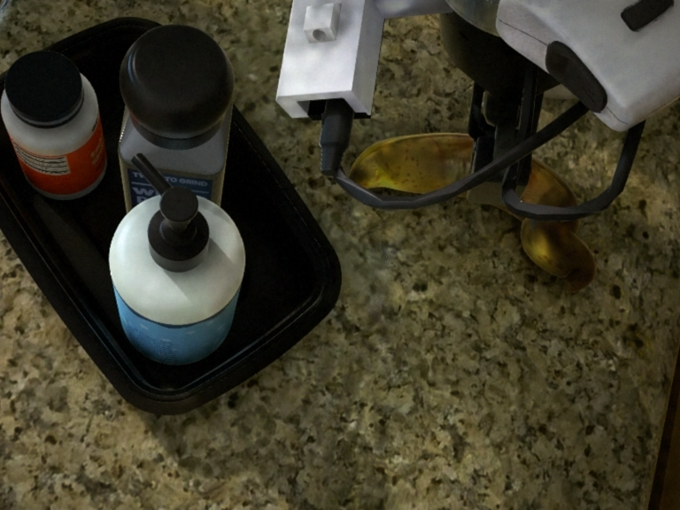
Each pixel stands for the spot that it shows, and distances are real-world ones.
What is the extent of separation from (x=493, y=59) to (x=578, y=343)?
25.5 cm

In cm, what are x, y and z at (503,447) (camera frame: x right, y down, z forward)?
(9.9, 11.7, 57.7)

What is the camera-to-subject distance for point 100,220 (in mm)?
577

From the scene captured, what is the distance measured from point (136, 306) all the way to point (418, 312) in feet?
0.674

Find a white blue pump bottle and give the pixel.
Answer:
(207, 297)

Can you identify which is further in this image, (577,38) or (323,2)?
(323,2)

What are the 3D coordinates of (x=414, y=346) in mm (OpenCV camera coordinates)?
(46, 57, 588)

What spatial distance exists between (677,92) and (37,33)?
422 mm

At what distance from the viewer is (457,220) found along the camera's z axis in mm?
620

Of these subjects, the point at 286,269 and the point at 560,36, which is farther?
the point at 286,269

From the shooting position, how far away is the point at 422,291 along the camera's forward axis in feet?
1.970

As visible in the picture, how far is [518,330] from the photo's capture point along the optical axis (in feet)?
1.977

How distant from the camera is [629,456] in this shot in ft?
1.930

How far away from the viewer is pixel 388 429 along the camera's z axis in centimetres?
56.9

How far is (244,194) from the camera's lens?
588mm

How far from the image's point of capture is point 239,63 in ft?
2.070

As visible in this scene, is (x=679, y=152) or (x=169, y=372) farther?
(x=679, y=152)

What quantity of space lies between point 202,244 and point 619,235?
32.4 centimetres
